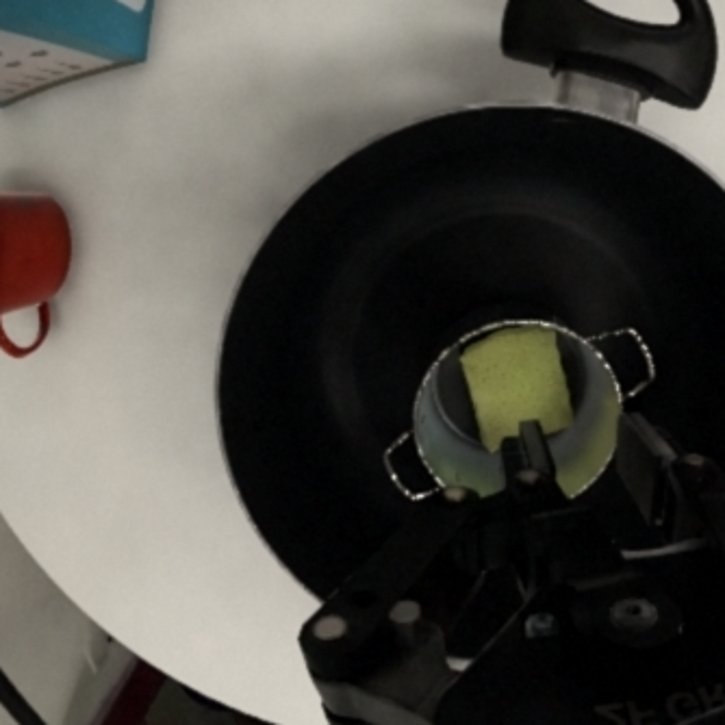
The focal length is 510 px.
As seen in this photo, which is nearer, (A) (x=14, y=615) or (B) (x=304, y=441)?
(B) (x=304, y=441)

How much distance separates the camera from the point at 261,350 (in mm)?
236

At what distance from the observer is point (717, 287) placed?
0.204 m

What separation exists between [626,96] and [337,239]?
0.506ft

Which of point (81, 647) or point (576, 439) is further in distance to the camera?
point (81, 647)

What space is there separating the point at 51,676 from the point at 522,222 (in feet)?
3.388

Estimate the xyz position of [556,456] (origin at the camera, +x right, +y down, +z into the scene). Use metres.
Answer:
(0.104, 0.051, 0.257)

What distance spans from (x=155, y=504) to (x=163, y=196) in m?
0.217

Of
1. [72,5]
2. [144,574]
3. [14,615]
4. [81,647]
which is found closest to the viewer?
[72,5]

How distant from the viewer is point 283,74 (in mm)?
261

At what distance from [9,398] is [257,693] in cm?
33.6

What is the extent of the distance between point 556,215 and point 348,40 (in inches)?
6.09

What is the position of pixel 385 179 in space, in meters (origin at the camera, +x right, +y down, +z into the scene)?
(0.008, -0.086, 0.229)

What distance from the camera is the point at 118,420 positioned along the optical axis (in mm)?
343

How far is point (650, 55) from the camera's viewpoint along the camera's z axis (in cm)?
13.2

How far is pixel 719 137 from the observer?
217mm

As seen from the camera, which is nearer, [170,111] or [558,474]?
[558,474]

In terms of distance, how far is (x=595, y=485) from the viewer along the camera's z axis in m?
0.280

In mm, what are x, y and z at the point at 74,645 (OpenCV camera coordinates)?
(-592, 525, 787)

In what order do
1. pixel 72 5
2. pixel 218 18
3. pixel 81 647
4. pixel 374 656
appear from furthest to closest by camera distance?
pixel 81 647
pixel 218 18
pixel 72 5
pixel 374 656

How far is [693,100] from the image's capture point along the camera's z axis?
0.452 feet

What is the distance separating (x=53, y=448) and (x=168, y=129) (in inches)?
10.24

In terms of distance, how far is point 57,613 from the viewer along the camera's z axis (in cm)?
75.9
